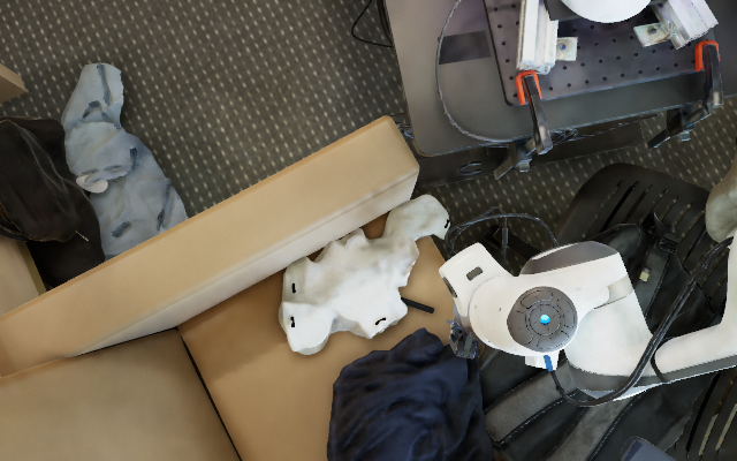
Of point <372, 252> and point <141, 431>, the one farther from the camera is point <372, 252>.
As for point <466, 165> and point <650, 385>, the farther away is point <466, 165>.
Point <73, 326> lies at a distance from the white cloth at pixel <320, 292> of about 39.8cm.
Checking the white cloth at pixel <320, 292> against point <73, 326>, the one with less depth is point <73, 326>.
The z-distance from the camera to point <53, 138> is 150.3cm.
The depth of point <569, 229> is 117.1cm.
